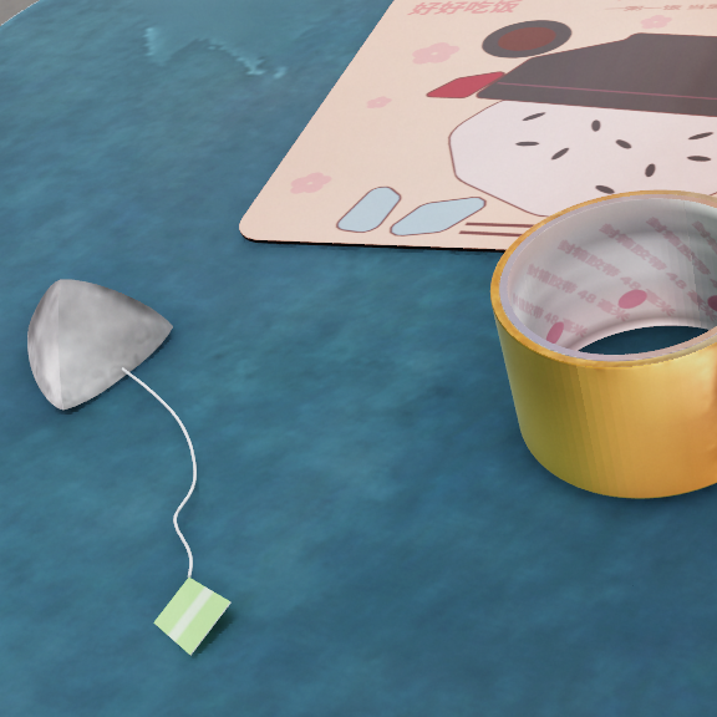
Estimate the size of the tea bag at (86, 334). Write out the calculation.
Physical size ≈ 4.6 cm
Edges: (37, 383), (126, 295)
Apparent size = √((126 - 37)² + (383 - 295)²) = 125 px
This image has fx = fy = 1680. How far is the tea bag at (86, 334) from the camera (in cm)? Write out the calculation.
Distance from the camera = focal length × physical size / apparent size = 1680 × 4.6 / 125 = 61.8 cm
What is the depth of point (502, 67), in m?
0.738
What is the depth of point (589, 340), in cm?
57.7
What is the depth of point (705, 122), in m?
0.672
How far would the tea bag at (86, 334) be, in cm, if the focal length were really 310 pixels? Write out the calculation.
Distance from the camera = focal length × physical size / apparent size = 310 × 4.6 / 125 = 11.4 cm
